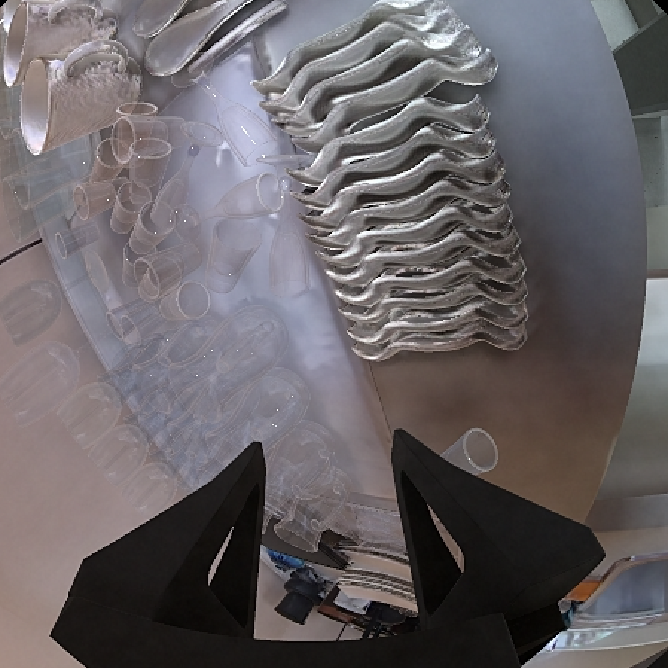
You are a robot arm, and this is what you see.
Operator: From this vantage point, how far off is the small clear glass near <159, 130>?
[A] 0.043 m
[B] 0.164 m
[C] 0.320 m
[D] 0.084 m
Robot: [B]
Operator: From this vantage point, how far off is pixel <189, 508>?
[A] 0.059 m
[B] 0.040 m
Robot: [A]
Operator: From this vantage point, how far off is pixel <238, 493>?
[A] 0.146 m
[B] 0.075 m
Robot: [B]
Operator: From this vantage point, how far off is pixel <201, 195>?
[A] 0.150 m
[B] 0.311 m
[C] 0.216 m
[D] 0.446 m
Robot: [C]
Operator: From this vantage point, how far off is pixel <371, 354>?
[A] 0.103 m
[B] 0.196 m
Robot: [B]
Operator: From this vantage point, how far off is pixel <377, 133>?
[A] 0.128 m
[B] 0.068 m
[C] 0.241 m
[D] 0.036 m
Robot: [A]
